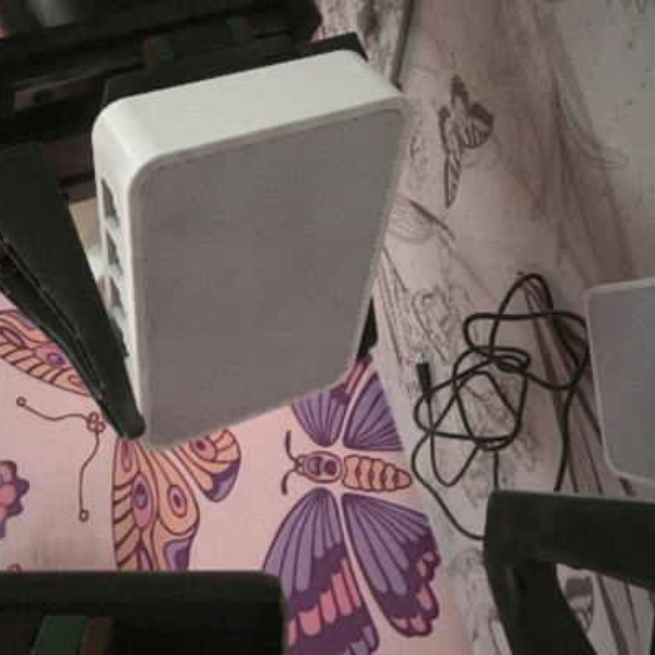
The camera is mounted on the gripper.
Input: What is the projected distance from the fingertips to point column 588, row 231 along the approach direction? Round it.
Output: 0.19 metres
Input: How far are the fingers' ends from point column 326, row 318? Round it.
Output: 0.08 metres
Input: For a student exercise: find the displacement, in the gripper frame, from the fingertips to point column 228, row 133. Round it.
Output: 0.00 metres left, 0.07 metres up, 0.03 metres forward
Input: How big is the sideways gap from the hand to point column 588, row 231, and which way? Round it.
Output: 0.14 metres right
